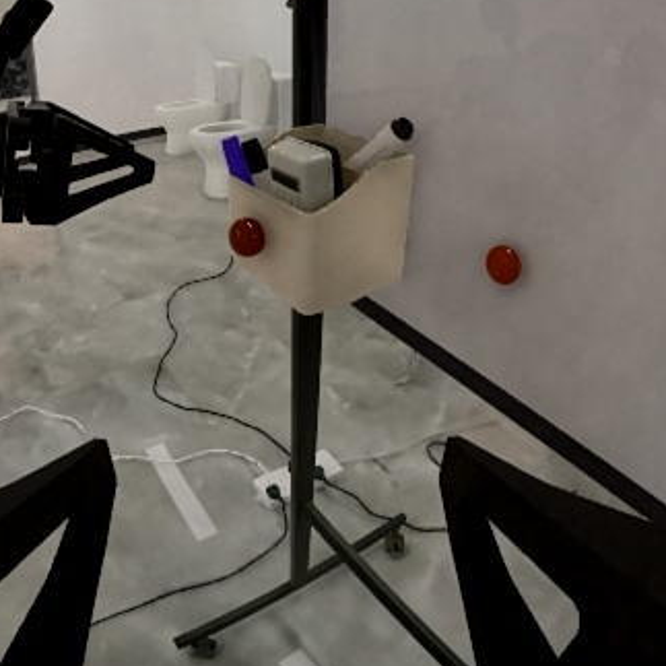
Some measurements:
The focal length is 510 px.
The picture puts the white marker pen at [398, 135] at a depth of 12.4 inches.
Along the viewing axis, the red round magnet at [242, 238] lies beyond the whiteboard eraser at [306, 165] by 2.0 inches.
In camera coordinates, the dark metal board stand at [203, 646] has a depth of 34.3 inches.
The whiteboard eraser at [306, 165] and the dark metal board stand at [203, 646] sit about 37.9 inches from each other.
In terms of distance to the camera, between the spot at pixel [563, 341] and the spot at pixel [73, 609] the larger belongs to the spot at pixel [563, 341].
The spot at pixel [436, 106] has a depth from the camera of 12.8 inches.
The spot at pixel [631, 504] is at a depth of 11.7 inches.
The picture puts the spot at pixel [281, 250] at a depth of 14.1 inches.
